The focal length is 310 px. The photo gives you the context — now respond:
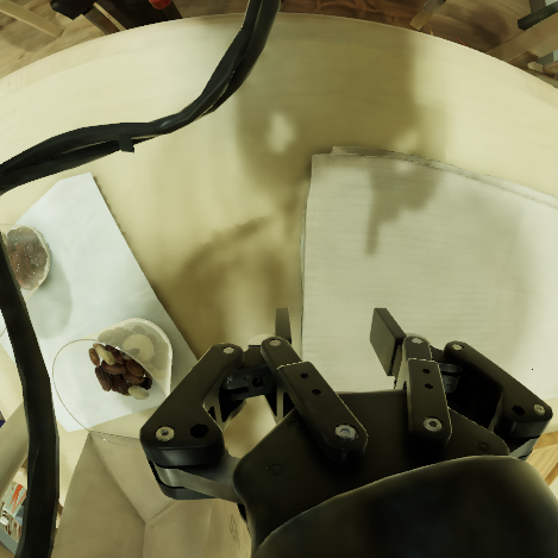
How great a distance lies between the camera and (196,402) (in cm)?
8.7

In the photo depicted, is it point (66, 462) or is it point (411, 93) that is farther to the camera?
point (66, 462)

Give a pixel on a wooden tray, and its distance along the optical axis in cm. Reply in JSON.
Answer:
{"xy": [544, 445], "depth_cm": 26.9}

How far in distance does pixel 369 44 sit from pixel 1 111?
0.982 ft

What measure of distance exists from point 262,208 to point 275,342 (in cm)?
11.1

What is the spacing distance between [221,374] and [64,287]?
7.73 inches

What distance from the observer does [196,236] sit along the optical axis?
21.2 cm

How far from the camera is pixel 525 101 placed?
175mm

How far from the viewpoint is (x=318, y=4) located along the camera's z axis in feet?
2.45

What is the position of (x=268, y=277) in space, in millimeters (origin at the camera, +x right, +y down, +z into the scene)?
(-8, -1, 222)

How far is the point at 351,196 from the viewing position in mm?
198

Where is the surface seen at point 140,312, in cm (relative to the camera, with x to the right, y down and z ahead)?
(-10.7, 2.4, 22.6)

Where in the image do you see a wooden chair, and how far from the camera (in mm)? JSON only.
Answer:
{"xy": [520, 58], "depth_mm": 309}

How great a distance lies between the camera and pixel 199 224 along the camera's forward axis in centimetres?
21.0

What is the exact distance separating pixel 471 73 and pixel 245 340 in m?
0.28

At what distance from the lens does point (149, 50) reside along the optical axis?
170 mm

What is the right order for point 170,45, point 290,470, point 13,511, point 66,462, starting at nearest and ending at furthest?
point 290,470, point 170,45, point 66,462, point 13,511

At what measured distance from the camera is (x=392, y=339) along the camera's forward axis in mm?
137

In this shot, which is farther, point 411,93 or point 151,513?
point 151,513
